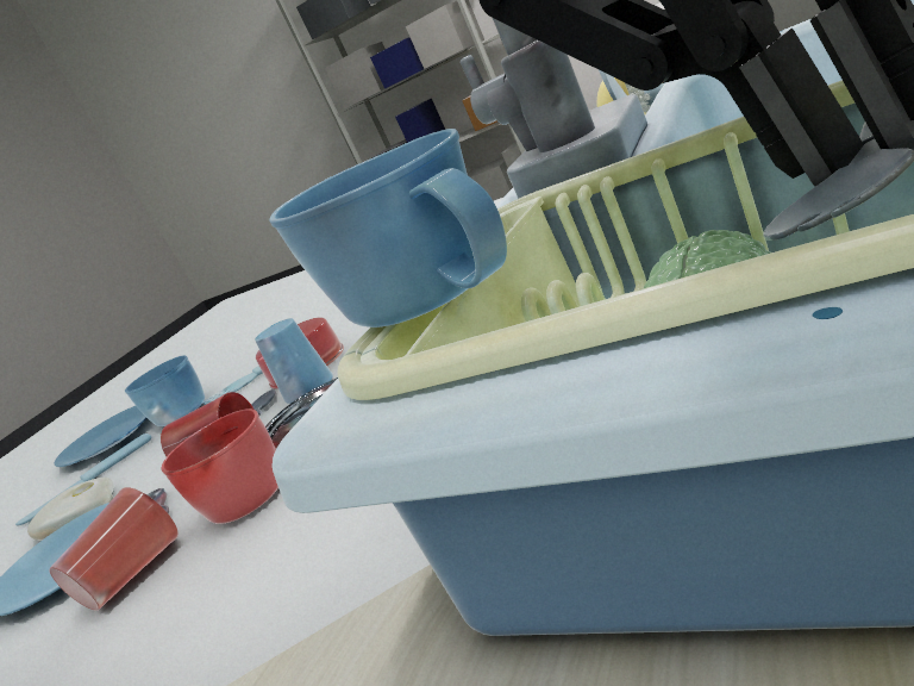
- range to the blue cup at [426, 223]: 19.0 cm
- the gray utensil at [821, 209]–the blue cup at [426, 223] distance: 9.4 cm
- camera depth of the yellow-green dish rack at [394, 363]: 17.5 cm
